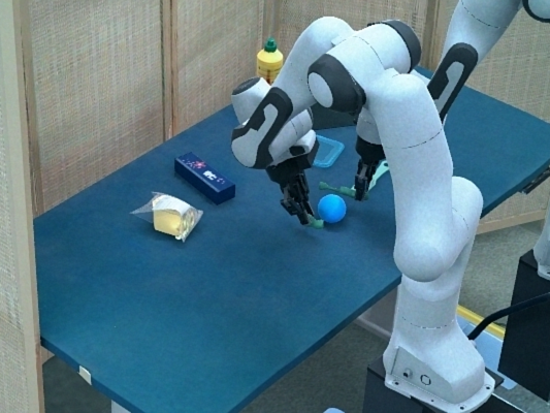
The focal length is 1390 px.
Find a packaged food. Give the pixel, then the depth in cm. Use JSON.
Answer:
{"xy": [174, 210], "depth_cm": 295.9}

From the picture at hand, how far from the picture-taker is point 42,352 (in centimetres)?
367.9

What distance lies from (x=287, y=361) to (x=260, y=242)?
382 millimetres

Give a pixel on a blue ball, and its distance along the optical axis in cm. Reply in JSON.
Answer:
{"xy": [333, 205], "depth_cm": 303.2}

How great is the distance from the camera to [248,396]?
8.592ft

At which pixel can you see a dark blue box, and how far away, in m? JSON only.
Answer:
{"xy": [192, 171], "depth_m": 3.137}

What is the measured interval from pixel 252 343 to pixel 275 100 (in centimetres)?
48.8

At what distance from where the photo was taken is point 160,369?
104.77 inches

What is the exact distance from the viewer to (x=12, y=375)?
285.0 centimetres

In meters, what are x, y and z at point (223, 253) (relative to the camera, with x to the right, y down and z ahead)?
(-0.110, 0.100, 2.961)

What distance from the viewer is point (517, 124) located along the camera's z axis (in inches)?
135.40

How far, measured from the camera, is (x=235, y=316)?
2.797 meters

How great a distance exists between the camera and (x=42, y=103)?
3.307m

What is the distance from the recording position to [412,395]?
2627 mm

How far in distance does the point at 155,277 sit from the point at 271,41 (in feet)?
2.258

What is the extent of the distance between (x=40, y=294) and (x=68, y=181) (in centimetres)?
71.5

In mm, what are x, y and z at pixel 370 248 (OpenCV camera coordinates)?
(208, 90, 3002)

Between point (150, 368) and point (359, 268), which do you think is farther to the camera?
point (359, 268)

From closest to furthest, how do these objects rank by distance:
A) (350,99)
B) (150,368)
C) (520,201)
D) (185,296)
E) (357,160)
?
(350,99)
(150,368)
(185,296)
(357,160)
(520,201)

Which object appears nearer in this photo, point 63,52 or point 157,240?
point 157,240
